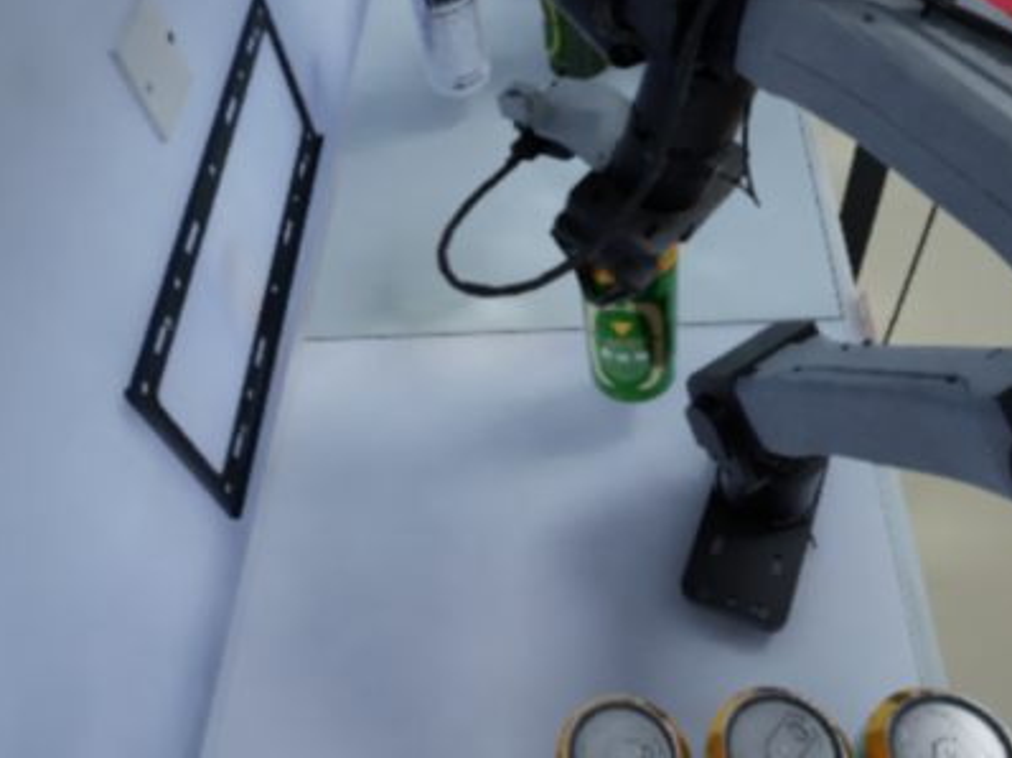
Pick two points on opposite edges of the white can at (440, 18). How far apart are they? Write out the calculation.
Actual span ≈ 6.6 cm
Edges: (414, 25), (480, 9)
Apparent span = √((480 − 414)² + (25 − 9)²) = 68 px
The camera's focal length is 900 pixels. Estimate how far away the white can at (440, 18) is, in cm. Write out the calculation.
Depth = focal length × actual span ÷ apparent span = 900 × 6.6 ÷ 68 = 87.4 cm
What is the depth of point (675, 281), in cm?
60.1
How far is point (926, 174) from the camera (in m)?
0.334
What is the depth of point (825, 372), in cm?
47.9
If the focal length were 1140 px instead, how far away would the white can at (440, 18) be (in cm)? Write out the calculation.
Depth = focal length × actual span ÷ apparent span = 1140 × 6.6 ÷ 68 = 110.6 cm
